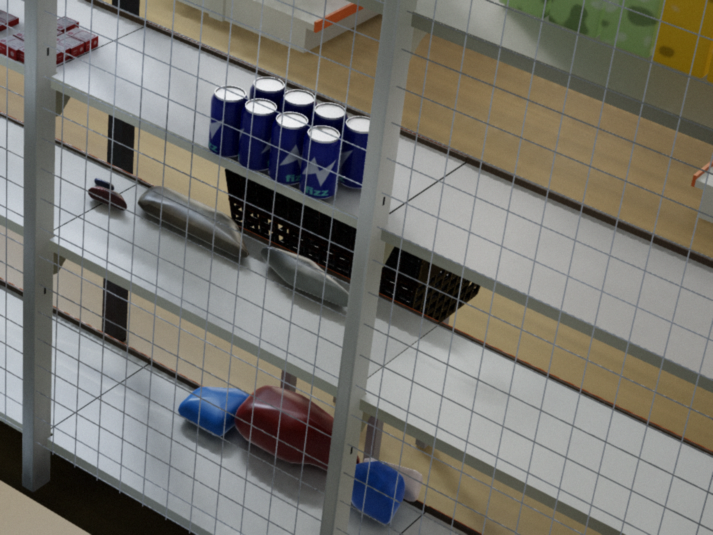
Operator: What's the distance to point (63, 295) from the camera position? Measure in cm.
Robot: 458 cm
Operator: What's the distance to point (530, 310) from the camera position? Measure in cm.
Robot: 473 cm
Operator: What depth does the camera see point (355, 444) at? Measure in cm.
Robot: 337 cm
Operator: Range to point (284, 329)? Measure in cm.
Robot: 346 cm
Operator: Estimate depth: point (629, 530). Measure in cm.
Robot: 307 cm
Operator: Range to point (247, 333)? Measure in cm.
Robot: 344 cm
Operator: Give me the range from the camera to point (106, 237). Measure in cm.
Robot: 367 cm
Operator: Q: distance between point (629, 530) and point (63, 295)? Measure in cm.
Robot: 196 cm
